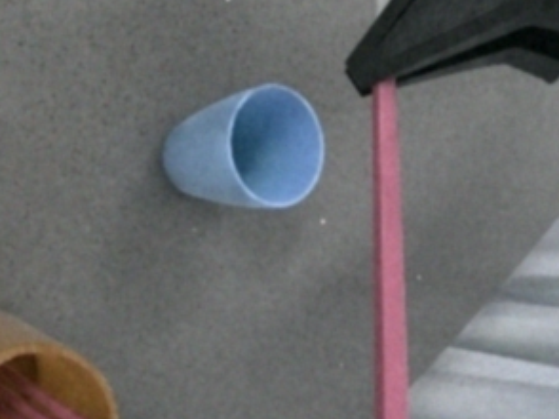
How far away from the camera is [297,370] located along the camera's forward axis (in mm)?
523

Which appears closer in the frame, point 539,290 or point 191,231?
point 191,231

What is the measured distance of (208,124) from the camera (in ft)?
1.232

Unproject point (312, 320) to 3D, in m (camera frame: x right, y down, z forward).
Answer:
(0.029, 0.101, 0.535)

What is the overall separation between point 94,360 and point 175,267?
0.310 ft

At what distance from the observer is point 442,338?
660 millimetres

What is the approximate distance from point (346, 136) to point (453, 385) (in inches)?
12.80

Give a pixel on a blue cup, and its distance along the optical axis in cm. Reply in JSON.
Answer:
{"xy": [276, 132], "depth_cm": 42.8}

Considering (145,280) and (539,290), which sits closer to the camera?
(145,280)

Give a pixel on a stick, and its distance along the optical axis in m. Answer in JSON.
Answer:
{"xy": [390, 414], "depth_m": 0.161}

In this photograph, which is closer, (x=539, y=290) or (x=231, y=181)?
(x=231, y=181)

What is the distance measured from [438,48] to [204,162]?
0.233m

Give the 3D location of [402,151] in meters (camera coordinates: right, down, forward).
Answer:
(0.129, -0.061, 0.617)

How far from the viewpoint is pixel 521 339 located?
697 mm

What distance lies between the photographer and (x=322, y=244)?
21.41 inches

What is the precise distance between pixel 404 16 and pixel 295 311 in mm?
381

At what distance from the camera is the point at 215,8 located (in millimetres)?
470

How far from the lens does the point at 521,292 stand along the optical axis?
29.43 inches

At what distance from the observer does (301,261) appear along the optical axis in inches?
20.78
